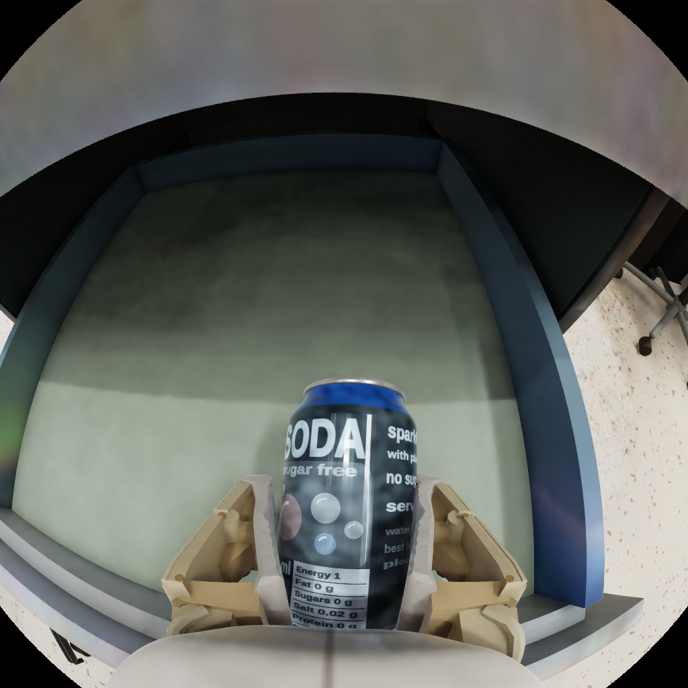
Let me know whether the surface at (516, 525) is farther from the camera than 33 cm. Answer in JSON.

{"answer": false}

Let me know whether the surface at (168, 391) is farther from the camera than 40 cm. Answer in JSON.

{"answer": false}

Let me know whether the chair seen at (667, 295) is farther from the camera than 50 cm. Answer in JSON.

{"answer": true}

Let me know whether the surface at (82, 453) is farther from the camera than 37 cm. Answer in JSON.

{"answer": false}

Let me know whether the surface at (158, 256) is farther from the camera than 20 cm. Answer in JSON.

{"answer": true}

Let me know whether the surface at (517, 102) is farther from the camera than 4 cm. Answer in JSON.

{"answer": true}

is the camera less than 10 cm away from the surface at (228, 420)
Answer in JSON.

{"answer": false}

